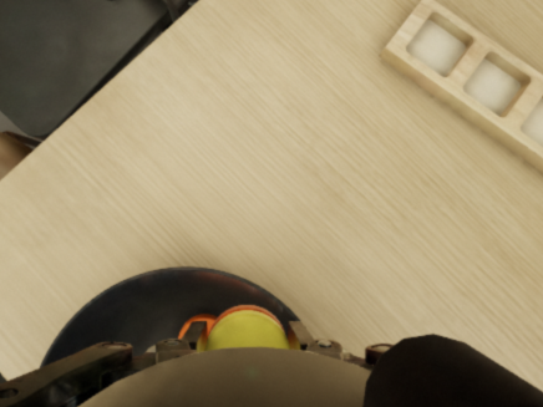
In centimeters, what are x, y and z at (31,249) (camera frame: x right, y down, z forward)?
(-17.9, 3.4, 26.5)

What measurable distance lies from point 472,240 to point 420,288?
0.05 m

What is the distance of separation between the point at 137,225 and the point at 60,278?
0.07 metres

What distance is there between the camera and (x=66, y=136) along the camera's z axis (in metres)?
0.28

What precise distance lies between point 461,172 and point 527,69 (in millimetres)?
88

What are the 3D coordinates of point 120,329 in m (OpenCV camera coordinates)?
(-0.105, 0.087, 0.251)

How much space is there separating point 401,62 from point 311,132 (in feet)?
0.28

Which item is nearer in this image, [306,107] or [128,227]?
[128,227]

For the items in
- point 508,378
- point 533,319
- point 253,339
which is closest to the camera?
point 508,378

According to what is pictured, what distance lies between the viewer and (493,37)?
1.020 feet

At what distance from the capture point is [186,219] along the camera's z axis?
0.908ft

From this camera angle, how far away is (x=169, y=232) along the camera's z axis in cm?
27.5

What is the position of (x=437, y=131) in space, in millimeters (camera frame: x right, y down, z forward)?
(127, -56, 300)

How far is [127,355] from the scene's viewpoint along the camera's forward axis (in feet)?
0.39

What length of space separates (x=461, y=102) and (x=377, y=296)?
15.6 centimetres

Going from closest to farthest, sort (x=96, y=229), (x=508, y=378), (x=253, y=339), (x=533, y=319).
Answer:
(x=508, y=378)
(x=253, y=339)
(x=96, y=229)
(x=533, y=319)

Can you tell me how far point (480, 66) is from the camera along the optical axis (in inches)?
11.92

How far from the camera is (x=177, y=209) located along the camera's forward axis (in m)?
0.28

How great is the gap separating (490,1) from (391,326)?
0.27 metres

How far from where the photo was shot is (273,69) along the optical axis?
0.29 m

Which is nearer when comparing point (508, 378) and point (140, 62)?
point (508, 378)

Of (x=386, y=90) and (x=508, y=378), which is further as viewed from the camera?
(x=386, y=90)

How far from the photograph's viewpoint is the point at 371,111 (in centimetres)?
29.7
